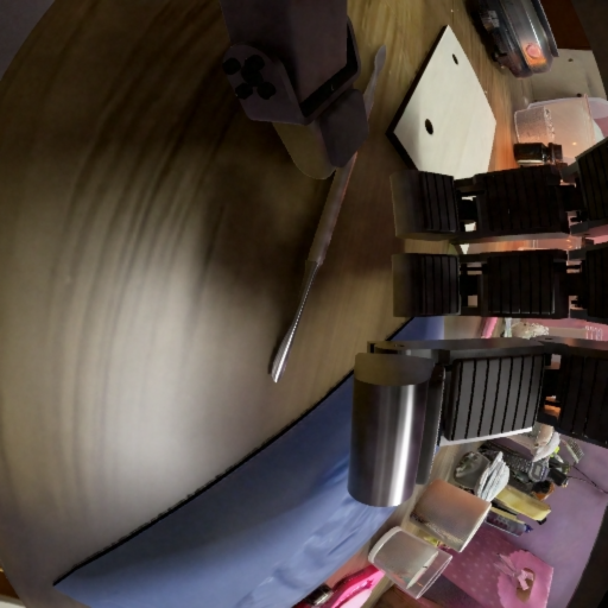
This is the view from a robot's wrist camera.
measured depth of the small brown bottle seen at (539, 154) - 239 mm
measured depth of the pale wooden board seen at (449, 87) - 148 mm
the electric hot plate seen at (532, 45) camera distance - 163 mm
